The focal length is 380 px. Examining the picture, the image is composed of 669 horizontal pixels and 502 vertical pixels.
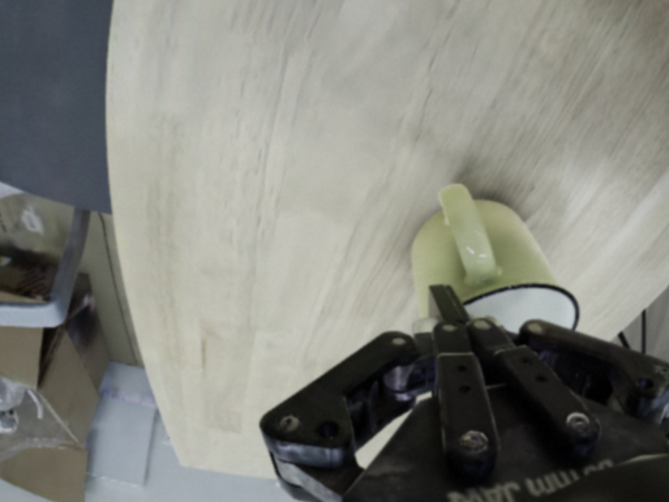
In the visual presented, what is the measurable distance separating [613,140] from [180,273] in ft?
1.066

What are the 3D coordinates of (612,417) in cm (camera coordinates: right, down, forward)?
(6.9, 4.2, 7.0)

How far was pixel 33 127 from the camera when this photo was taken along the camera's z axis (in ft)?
1.363

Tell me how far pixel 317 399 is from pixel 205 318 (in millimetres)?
248

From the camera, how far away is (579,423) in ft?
0.212

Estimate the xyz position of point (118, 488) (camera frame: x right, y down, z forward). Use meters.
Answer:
(-1.009, 1.006, 1.261)

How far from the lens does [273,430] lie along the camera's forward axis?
0.274 feet

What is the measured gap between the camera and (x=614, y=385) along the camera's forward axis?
0.086 m

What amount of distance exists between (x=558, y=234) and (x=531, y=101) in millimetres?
113

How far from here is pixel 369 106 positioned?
0.636ft

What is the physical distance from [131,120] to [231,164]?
7.0 centimetres

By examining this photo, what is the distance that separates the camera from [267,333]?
1.075ft

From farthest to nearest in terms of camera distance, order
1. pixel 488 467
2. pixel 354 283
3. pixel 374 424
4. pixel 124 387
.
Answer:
pixel 124 387, pixel 354 283, pixel 374 424, pixel 488 467

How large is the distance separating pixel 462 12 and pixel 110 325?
5.652 ft

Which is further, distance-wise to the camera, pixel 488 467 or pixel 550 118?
pixel 550 118

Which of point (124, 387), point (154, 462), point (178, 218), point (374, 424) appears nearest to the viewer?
point (374, 424)

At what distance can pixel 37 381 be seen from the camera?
0.884 m

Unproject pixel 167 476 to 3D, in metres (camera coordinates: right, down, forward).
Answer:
(-0.788, 0.977, 1.377)

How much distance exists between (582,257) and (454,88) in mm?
186

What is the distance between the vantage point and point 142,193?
0.230 metres

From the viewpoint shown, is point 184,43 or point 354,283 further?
point 354,283

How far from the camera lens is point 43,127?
0.418m

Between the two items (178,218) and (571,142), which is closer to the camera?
(571,142)
